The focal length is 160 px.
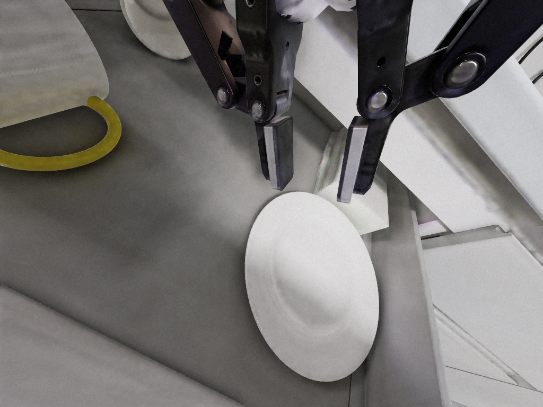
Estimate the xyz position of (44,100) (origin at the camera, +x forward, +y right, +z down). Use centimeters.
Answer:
(11.0, -15.2, -6.9)

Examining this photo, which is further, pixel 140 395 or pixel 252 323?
pixel 252 323

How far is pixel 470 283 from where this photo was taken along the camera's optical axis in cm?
25.9

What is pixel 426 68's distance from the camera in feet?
0.159

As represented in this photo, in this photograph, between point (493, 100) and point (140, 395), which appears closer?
point (140, 395)

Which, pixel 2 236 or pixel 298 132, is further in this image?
pixel 298 132

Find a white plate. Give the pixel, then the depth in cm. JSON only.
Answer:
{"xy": [316, 306], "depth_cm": 17.8}

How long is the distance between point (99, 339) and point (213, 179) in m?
0.143

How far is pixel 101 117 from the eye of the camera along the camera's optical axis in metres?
0.154

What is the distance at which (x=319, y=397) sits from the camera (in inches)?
5.80

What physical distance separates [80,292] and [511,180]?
35.6cm

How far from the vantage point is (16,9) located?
88 millimetres

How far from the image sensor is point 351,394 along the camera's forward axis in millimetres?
162

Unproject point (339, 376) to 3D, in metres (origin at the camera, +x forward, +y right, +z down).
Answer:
(0.143, 0.059, 0.151)

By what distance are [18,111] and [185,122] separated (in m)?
0.117

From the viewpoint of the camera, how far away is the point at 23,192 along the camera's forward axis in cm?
11.1

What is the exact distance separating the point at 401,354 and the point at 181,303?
0.216 m

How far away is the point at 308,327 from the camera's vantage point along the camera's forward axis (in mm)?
160
